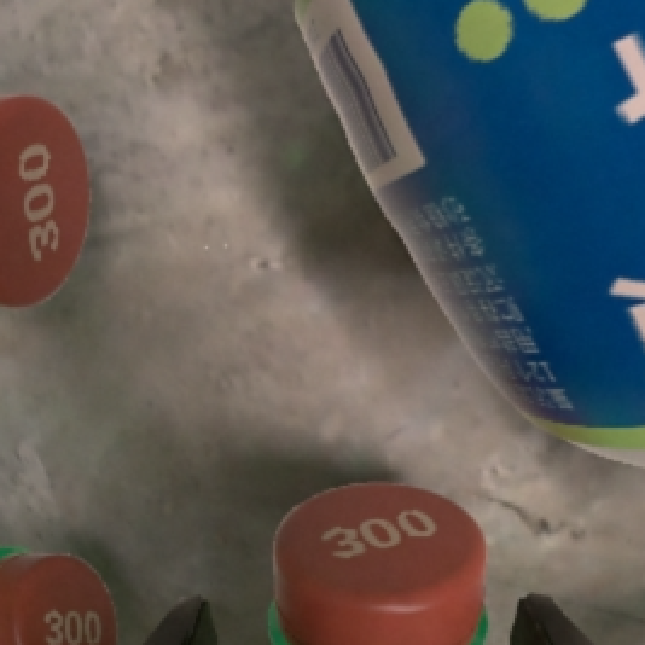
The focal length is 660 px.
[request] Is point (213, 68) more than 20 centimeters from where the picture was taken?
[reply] No
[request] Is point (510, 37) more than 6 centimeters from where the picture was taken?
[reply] No
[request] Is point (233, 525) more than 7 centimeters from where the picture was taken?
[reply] Yes
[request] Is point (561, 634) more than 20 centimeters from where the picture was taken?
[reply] No
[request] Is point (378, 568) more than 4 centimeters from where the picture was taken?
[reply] Yes
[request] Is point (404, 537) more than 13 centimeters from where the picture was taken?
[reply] No
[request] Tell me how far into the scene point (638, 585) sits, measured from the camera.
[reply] Around 11.3 centimeters
